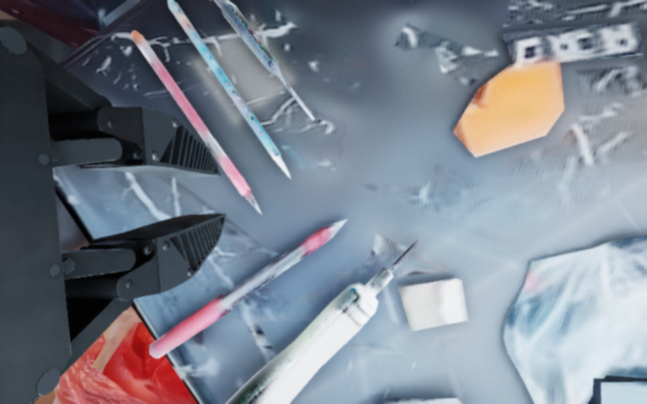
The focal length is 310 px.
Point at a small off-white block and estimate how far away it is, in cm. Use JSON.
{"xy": [423, 300], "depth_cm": 21.2}
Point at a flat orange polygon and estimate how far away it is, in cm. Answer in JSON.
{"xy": [526, 88], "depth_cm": 21.0}
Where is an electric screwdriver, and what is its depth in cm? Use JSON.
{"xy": [311, 348], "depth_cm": 20.0}
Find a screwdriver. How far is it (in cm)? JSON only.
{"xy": [250, 41], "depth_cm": 21.3}
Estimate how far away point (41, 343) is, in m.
0.07
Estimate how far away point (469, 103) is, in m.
0.21
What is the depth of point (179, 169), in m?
0.14
